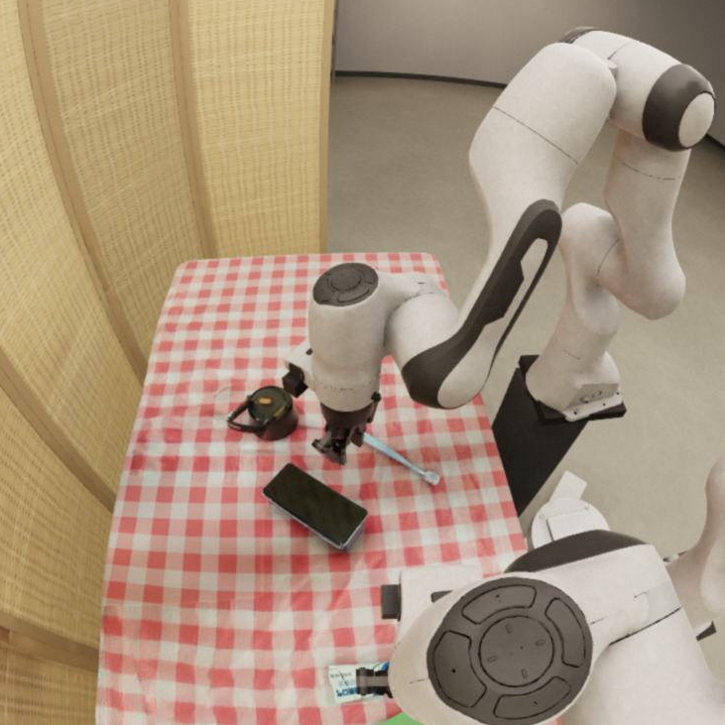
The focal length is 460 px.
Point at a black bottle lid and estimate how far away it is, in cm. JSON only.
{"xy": [274, 416], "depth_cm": 76.2}
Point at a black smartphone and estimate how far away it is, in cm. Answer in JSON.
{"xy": [328, 509], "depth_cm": 66.8}
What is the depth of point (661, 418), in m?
1.886
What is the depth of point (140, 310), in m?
1.393
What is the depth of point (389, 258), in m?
1.211
